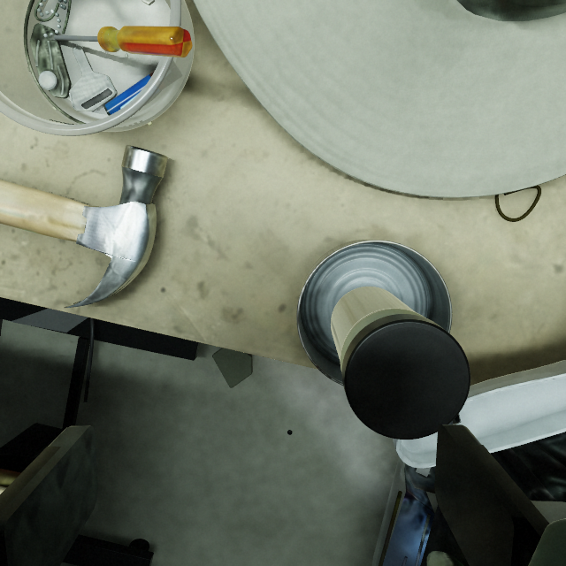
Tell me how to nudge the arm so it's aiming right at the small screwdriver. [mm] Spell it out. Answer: Seventy-nine millimetres left; one hundred forty-four millimetres up
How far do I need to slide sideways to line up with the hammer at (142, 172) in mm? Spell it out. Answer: Seventy-five millimetres left
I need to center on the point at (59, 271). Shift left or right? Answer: Left
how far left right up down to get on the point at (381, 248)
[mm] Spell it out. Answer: Sixty-four millimetres right; thirty-eight millimetres up
